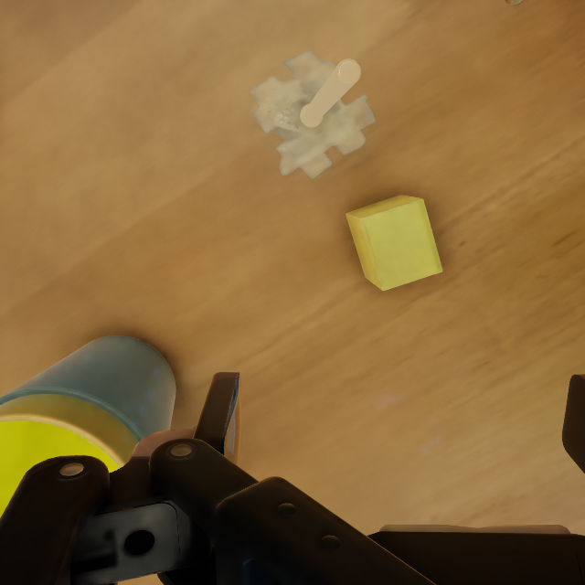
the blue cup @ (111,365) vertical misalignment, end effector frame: 2.8 centimeters down
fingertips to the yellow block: 10.0 centimeters
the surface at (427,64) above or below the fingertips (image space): above
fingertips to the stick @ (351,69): 9.0 centimeters
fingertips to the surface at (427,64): 15.7 centimeters
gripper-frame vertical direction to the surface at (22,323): down
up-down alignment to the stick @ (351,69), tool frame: 8.6 centimeters up
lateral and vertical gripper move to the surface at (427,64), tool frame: 3.0 centimeters right and 9.6 centimeters up
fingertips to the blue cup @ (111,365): 13.5 centimeters
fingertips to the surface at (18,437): 17.6 centimeters
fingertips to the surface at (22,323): 21.1 centimeters
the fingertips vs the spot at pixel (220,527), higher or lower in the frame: higher
